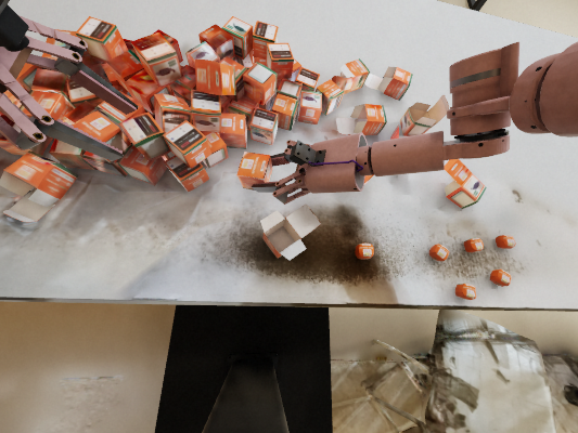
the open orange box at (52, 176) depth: 43.7 centimetres
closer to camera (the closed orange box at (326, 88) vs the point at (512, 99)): the point at (512, 99)
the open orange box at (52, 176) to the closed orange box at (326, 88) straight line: 55.0 centimetres
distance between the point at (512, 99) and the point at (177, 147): 43.1 centimetres
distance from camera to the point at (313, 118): 56.3 centimetres
